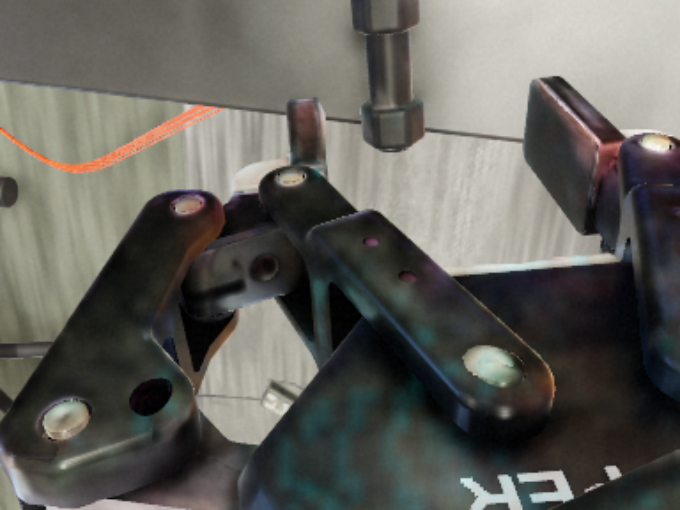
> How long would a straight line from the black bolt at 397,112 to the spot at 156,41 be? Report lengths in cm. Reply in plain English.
approx 8.7 cm
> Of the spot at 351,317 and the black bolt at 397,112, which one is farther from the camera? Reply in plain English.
the black bolt at 397,112
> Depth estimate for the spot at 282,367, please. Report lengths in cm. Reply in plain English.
Roughly 135.2 cm.
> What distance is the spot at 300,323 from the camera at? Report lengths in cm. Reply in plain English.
Maybe 12.5 cm.
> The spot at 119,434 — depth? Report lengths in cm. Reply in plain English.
I'd say 7.7 cm.
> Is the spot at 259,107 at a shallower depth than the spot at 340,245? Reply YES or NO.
NO
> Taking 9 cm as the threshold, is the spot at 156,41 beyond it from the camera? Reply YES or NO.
YES
